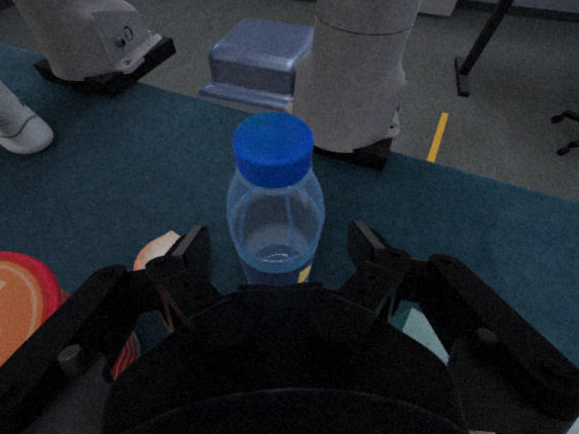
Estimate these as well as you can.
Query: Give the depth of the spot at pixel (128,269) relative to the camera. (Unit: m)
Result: 0.269 m
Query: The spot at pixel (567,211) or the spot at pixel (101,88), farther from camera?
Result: the spot at pixel (101,88)
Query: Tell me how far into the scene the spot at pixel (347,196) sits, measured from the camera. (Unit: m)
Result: 0.339 m
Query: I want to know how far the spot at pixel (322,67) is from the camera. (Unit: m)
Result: 0.295 m
